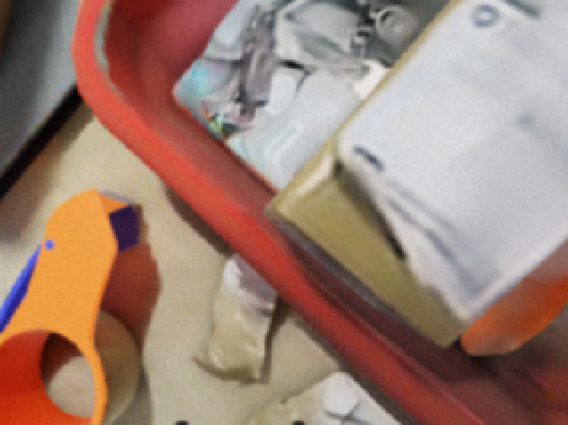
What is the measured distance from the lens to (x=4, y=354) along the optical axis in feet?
0.687

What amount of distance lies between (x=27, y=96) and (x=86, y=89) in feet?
0.351

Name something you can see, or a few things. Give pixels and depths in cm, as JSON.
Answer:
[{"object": "crumpled wrapper", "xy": [253, 299], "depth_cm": 23.4}, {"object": "small parcel", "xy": [559, 104], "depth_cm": 12.9}]

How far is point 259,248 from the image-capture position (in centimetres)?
16.5

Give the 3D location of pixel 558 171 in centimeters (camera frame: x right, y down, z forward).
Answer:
(7.8, -1.2, 12.9)

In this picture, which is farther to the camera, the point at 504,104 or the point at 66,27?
the point at 66,27

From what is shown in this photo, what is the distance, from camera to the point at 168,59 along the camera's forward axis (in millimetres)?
228

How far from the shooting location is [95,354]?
0.198m

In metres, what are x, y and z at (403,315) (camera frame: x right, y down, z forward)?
(0.035, 0.033, 0.129)

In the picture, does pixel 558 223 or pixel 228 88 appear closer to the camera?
pixel 558 223

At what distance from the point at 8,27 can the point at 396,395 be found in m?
0.322

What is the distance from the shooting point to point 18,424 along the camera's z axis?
211 millimetres

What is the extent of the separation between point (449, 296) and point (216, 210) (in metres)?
0.093

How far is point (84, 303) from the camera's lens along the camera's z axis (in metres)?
0.200

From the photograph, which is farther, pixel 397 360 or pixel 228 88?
pixel 228 88

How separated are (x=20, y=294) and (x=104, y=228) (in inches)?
2.62

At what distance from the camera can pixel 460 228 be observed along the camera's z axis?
128 millimetres

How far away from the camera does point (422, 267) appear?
0.128 meters
